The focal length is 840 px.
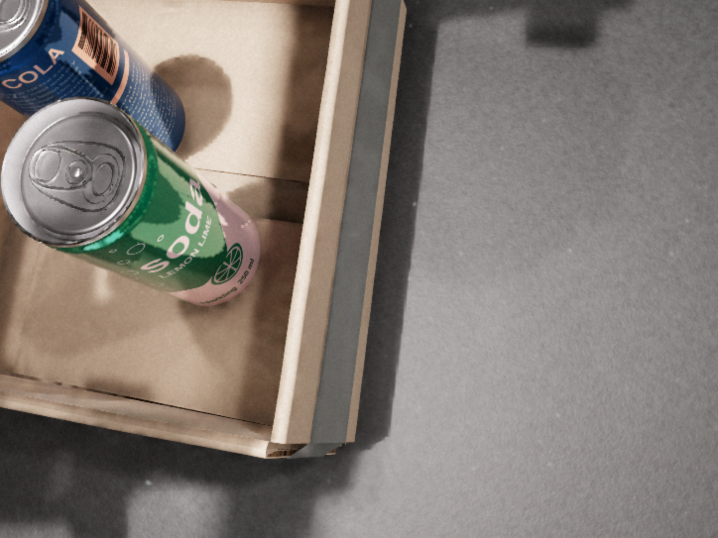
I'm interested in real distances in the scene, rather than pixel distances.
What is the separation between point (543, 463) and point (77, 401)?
0.637ft

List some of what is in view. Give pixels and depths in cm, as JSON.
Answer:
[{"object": "green can", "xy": [138, 223], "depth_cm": 27.9}]

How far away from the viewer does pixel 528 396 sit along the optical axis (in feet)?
1.209

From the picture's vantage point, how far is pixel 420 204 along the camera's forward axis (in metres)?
0.395

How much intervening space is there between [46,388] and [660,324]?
0.879 ft

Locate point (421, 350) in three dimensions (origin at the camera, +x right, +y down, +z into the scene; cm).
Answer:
(2.9, 3.7, 38.1)

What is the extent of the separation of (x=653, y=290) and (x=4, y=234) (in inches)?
12.37

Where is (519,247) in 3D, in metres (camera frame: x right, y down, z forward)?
(0.073, -0.010, 0.382)

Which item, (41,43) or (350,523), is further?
(350,523)

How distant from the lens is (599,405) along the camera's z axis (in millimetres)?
362

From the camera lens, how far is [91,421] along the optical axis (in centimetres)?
30.2

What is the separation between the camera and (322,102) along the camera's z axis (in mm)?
307

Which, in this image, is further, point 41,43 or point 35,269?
point 35,269

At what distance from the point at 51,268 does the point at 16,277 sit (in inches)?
0.77

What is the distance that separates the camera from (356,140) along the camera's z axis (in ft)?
1.100

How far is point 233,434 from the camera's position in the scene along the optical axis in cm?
29.3

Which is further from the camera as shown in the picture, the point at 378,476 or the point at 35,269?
the point at 35,269

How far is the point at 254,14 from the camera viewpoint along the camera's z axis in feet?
1.385
